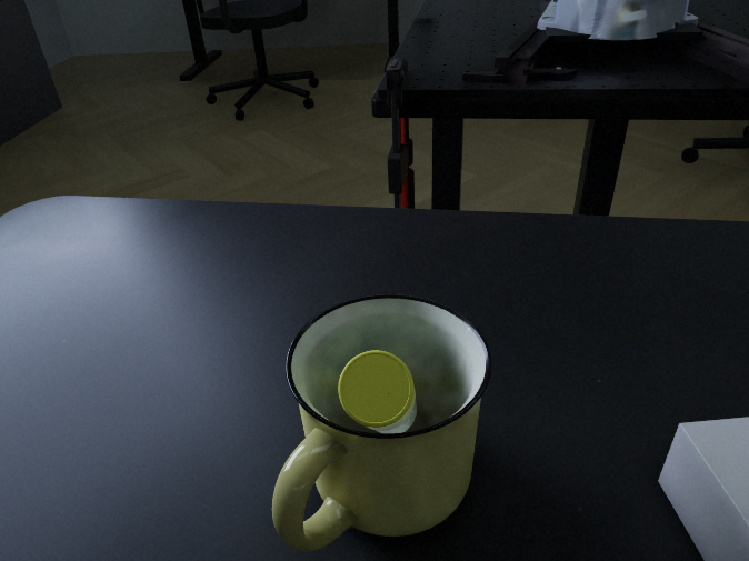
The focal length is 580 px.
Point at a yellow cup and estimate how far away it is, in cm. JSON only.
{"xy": [443, 354], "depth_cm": 30.6}
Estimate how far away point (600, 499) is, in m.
0.296
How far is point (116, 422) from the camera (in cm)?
36.4
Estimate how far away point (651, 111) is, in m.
0.628
